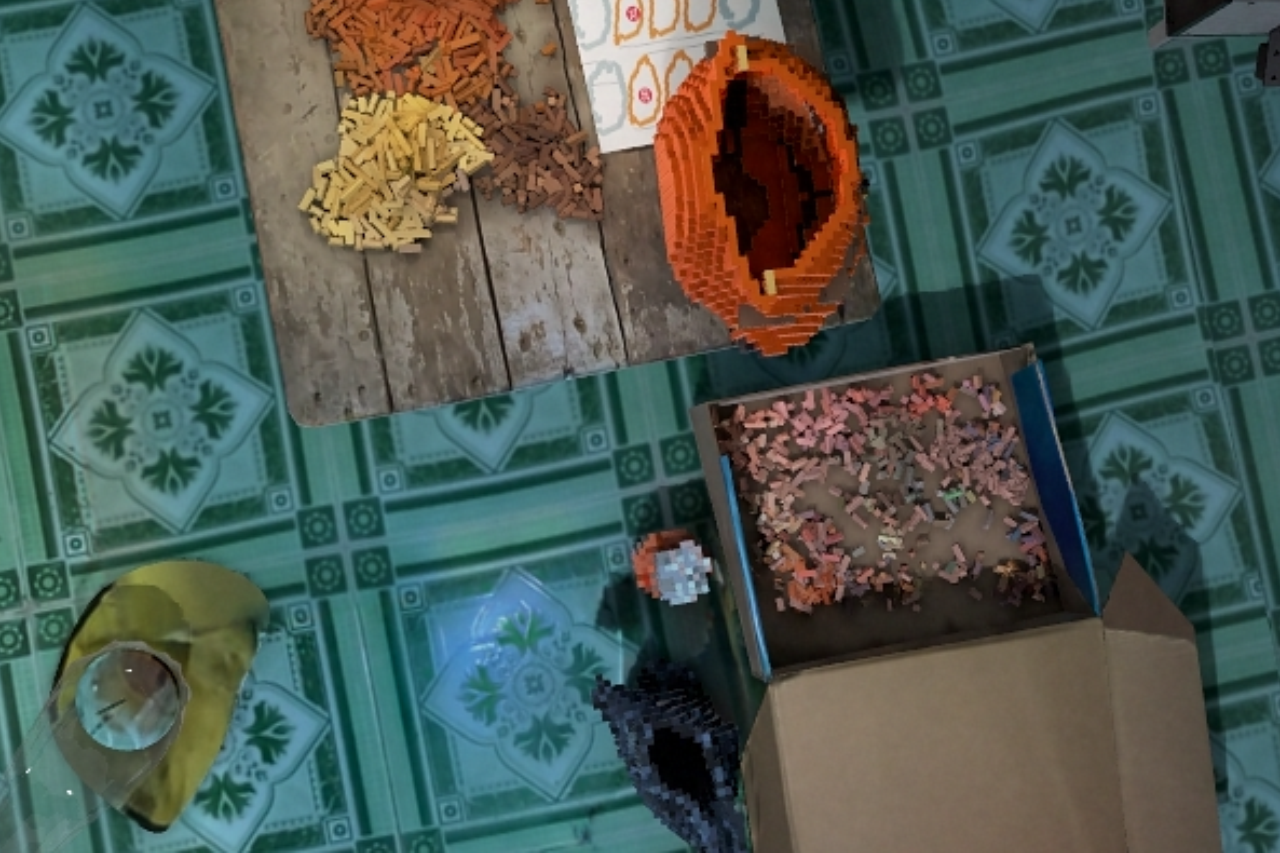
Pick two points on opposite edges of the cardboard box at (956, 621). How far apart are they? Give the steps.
Actual size ≈ 40.0 cm
Edge pixels: (746, 651), (1163, 592)
Size in pixels = √((1163 - 746)² + (651 - 592)²) = 421 px
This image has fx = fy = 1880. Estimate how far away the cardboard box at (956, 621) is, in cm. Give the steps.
Depth = focal length · actual size / size in pixels = 1880 · 40.0 / 421 = 178.6 cm
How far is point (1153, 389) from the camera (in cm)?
190.8
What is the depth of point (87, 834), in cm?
179.5
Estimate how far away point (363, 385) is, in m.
1.55
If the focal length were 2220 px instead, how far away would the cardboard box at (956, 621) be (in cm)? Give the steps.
Depth = focal length · actual size / size in pixels = 2220 · 40.0 / 421 = 210.9 cm
